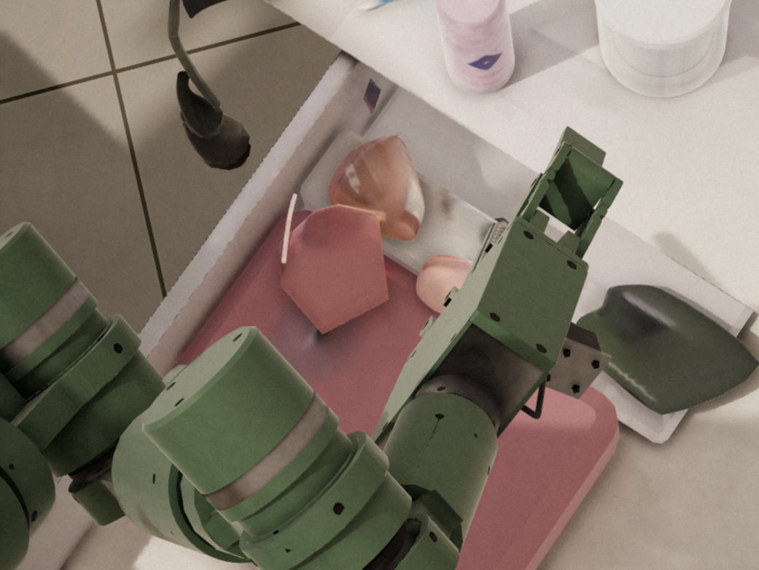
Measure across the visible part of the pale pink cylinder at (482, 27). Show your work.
Actual span ≈ 3.8 cm
Endpoints: (440, 35), (510, 23)
Apparent span = sqrt((510 - 440)^2 + (35 - 23)^2) = 71 px
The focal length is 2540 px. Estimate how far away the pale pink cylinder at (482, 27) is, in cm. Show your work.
Distance = focal length * actual span / apparent span = 2540 * 3.8 / 71 = 135.9 cm
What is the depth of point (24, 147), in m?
2.199
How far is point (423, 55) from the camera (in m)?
1.422
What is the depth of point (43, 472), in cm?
112.4
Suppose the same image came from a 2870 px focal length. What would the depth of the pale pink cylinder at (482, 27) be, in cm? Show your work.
Distance = focal length * actual span / apparent span = 2870 * 3.8 / 71 = 153.6 cm
